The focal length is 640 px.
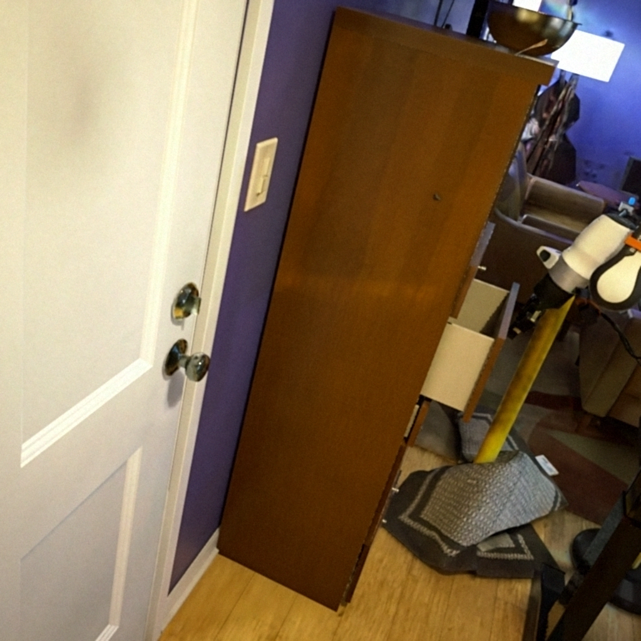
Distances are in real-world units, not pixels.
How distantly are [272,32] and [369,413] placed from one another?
85.9 cm

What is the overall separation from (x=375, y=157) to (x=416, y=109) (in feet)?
0.40

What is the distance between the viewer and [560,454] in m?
2.70

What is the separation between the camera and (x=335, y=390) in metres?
1.51

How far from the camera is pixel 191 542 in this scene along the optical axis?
5.425 feet

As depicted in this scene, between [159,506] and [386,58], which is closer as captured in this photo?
[386,58]

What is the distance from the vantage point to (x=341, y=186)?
1313mm

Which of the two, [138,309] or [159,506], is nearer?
[138,309]

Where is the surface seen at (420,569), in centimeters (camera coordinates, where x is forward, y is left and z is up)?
(200.3, -31.5, -78.1)

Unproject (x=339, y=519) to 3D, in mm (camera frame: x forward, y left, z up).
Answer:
(1663, -50, -520)

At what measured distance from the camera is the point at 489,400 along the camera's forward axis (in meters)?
2.94

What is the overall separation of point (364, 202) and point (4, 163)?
0.82m

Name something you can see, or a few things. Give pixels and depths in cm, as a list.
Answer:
- brown wooden furniture (469, 278): 130.2 cm
- silver metal bowl (506, 27): 124.3 cm
- barrier post (530, 360): 196.5 cm

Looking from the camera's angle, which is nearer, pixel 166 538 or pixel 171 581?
pixel 166 538

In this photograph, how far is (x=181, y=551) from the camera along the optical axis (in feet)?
5.24

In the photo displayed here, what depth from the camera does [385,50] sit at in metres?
1.18

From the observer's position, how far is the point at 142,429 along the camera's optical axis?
110.1 cm

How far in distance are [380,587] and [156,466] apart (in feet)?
3.24
